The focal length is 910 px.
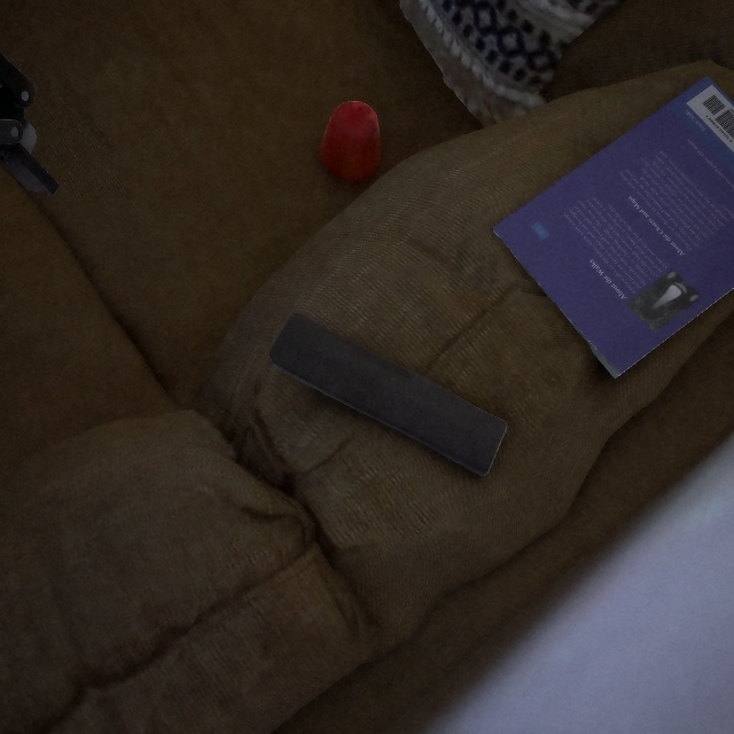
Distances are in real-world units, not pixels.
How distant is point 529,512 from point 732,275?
240 mm

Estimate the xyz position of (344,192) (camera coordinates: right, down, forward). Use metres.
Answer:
(-0.028, -0.219, 1.135)

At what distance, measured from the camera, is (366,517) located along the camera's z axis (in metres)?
0.634

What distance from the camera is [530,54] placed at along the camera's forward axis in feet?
3.456

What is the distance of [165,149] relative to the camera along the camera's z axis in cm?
111.8

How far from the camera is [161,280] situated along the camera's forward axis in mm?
1078

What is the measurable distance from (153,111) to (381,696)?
0.780 metres

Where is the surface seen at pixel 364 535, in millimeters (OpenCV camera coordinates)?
(-2, 117, 631)

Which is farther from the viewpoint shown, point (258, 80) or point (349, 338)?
point (258, 80)

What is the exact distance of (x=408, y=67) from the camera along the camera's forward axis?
1201 mm

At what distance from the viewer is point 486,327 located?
696 millimetres

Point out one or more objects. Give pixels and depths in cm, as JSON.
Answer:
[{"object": "purple book", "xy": [631, 213], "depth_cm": 72.1}, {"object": "black remote control", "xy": [380, 387], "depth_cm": 65.4}, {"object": "red cup", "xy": [341, 139], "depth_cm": 107.1}]

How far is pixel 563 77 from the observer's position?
104.9 centimetres

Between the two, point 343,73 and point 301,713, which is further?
point 343,73

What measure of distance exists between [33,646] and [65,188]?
66.8 cm

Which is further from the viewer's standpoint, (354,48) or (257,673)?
(354,48)

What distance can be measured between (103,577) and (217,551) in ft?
0.248

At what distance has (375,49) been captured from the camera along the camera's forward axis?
1.199 metres
